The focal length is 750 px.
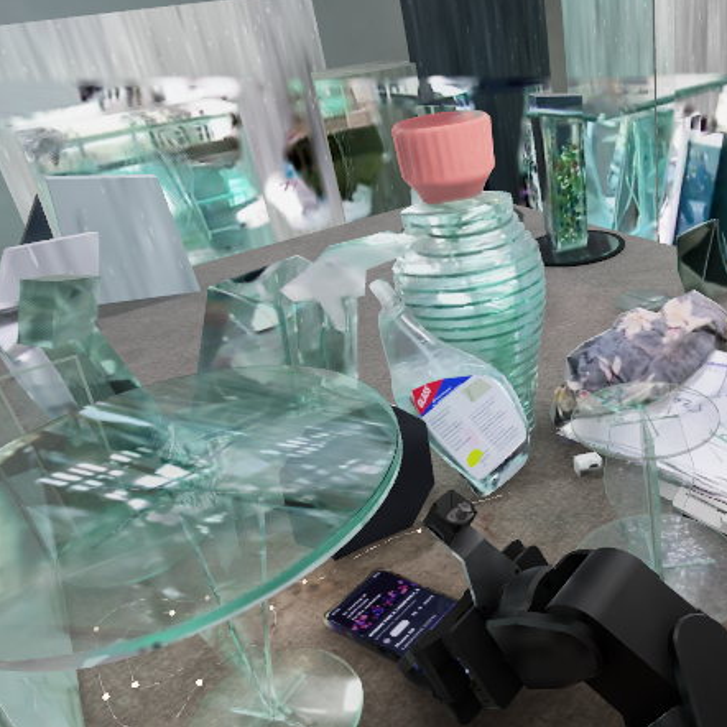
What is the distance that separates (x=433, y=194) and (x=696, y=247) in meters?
0.46

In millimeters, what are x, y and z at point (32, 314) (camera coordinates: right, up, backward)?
(-282, 41, -755)

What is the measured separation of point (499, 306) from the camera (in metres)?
0.72

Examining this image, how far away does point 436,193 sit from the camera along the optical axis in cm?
77.3

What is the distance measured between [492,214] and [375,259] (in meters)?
0.12

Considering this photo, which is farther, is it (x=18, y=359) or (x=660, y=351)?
(x=18, y=359)

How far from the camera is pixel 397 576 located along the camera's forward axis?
2.157 ft

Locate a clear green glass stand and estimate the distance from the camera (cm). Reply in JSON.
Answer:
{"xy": [648, 456], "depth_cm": 48.6}

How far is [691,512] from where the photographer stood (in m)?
0.64

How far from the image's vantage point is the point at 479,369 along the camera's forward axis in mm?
720

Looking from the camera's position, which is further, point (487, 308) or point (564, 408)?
point (564, 408)

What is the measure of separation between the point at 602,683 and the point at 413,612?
0.696 ft

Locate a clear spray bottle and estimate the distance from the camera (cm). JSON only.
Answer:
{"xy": [428, 375], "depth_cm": 71.6}

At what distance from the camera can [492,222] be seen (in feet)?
2.37

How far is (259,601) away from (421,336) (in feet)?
1.26

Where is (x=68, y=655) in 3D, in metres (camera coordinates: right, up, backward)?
(-0.125, -0.131, -0.364)

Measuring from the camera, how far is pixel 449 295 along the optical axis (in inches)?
28.43

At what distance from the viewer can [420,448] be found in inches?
28.02
